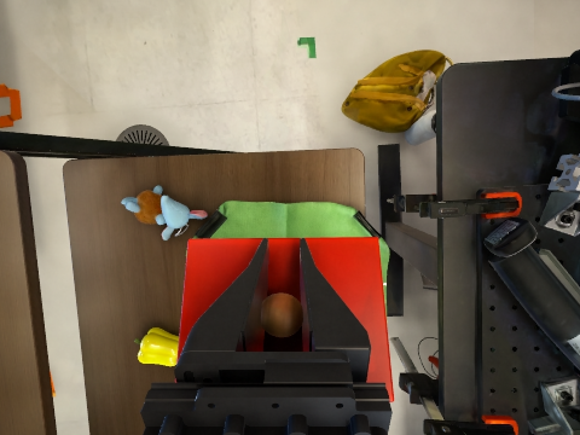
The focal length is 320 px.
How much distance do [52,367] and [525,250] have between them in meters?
1.66

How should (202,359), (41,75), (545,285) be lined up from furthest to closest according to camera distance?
1. (41,75)
2. (545,285)
3. (202,359)

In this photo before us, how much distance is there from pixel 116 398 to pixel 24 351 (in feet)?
0.64

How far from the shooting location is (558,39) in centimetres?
103.4

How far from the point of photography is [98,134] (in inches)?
47.86

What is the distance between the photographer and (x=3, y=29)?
121.5 centimetres

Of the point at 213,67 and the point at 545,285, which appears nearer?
the point at 545,285

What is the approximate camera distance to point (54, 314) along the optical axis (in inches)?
51.13

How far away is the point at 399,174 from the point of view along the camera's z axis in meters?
1.09

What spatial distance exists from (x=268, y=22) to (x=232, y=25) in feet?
0.42

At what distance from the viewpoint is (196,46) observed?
1.15m

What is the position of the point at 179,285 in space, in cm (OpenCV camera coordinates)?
(-16.7, 10.4, 49.3)

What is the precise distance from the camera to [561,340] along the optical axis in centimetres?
32.2

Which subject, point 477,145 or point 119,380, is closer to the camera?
point 477,145

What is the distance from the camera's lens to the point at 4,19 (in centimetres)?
121.2

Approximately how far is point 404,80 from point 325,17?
36.6cm

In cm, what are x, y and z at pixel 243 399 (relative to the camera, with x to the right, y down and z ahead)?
(-1.4, 5.6, 9.9)
